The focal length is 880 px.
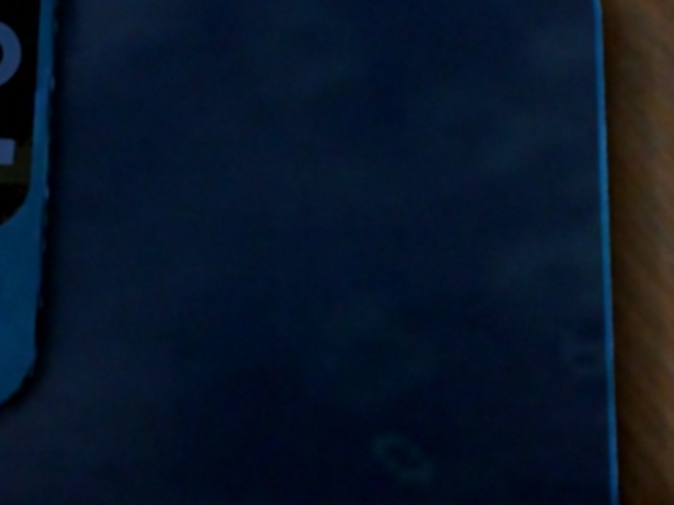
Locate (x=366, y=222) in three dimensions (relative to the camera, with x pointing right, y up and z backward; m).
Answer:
(0.003, 0.003, -0.088)

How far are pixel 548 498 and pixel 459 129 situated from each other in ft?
0.120

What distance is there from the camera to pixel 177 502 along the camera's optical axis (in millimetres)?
81

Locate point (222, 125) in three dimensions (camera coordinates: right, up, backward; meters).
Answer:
(-0.012, 0.013, -0.088)

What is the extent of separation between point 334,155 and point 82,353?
3.2 cm

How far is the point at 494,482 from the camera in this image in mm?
85

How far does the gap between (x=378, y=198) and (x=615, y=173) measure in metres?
0.029

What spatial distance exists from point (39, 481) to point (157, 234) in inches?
1.03

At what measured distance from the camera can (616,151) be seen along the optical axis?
101 mm

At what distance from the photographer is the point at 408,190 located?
8.9cm

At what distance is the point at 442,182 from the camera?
0.295 feet

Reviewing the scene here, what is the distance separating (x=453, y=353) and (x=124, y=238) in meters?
0.034

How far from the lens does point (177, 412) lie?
0.271 feet

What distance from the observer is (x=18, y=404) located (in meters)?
0.081

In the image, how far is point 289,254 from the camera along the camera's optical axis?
0.284ft

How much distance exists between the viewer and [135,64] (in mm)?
88

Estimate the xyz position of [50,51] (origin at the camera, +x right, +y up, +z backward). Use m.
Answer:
(-0.029, 0.020, -0.086)
